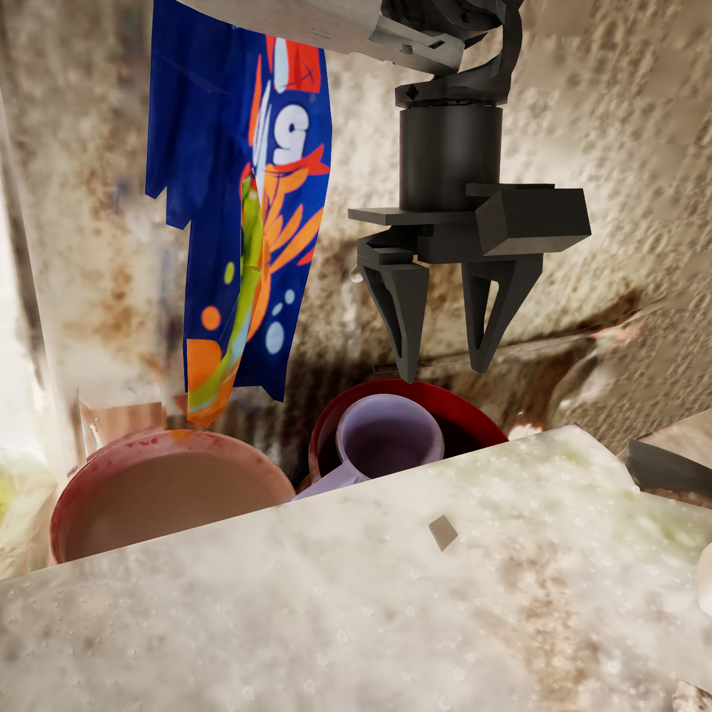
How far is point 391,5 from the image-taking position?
14.00 inches

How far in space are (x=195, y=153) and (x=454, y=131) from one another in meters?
0.427

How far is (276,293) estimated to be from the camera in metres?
0.852

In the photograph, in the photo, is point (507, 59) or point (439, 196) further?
point (439, 196)

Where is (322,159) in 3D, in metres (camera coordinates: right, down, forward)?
(-0.040, -0.235, 0.776)

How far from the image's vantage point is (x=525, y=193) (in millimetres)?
283

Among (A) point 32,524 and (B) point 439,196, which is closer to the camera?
(B) point 439,196

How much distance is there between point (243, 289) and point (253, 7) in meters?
0.481

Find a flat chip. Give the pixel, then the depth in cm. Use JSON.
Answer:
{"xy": [441, 532], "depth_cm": 44.2}

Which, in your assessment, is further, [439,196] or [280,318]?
[280,318]

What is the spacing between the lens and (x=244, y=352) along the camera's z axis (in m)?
0.883

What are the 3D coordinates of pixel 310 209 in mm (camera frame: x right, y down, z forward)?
(-57, -183, 809)

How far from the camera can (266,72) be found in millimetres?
678

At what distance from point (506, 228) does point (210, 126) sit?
489 mm

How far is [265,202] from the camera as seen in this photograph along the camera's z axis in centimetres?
76.8

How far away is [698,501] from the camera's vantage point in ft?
1.657

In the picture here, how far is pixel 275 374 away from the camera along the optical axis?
923 mm

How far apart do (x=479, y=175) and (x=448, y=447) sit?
77.8cm
